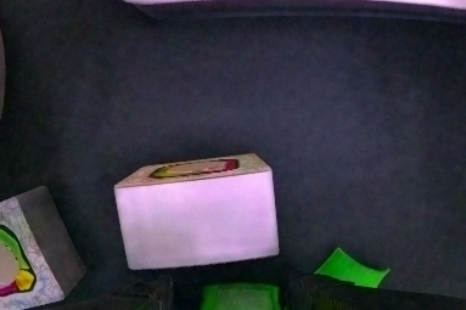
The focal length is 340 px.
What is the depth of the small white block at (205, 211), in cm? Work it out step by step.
True size ~ 3.6 cm
Edge pixels: (119, 222), (274, 203)
Size in pixels = sqrt((274 - 119)**2 + (222 - 203)**2) = 156 px
Depth = focal length * true size / size in pixels = 340 * 3.6 / 156 = 7.8 cm
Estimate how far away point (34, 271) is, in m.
0.090
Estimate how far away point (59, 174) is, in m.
0.112
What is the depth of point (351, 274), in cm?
10.3
